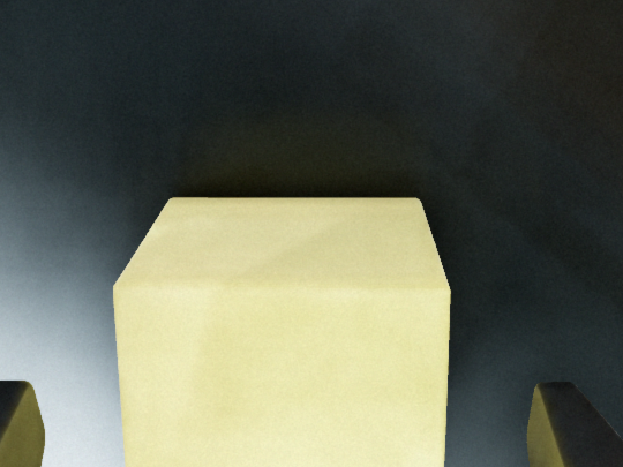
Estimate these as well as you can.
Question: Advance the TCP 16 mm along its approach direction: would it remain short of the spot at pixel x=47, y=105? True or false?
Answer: true

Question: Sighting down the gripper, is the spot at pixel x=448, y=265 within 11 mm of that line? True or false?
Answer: false

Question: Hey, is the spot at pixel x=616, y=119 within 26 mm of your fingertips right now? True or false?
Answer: false

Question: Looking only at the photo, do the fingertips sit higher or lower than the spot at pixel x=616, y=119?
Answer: lower

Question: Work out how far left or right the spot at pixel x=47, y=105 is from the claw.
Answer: left 33 mm

